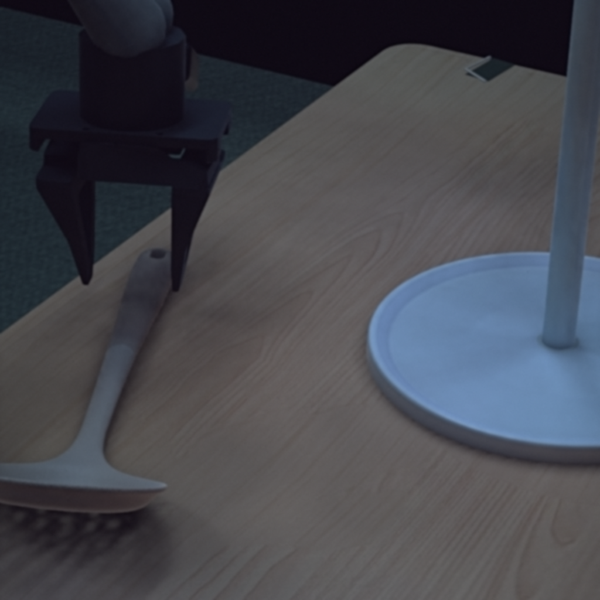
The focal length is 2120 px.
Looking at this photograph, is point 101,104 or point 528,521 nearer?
point 528,521

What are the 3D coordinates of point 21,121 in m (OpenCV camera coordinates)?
(-0.375, -0.240, 2.848)

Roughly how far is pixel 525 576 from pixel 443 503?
0.068m

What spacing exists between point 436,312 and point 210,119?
0.172m

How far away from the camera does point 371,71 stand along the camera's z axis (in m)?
1.516

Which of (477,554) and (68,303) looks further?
(68,303)

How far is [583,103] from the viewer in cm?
108.0

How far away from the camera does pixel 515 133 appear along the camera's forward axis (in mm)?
1429

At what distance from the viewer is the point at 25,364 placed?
115.6cm

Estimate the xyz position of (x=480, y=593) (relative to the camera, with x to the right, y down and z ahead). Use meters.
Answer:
(0.084, 0.137, 0.986)

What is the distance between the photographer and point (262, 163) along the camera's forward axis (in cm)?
138.0

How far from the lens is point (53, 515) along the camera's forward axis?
1033mm

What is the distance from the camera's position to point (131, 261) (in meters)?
1.260

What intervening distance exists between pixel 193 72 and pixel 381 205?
0.170 meters

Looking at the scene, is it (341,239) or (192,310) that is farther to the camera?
(341,239)

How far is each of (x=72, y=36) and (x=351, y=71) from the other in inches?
27.11

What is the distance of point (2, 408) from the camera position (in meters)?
1.116
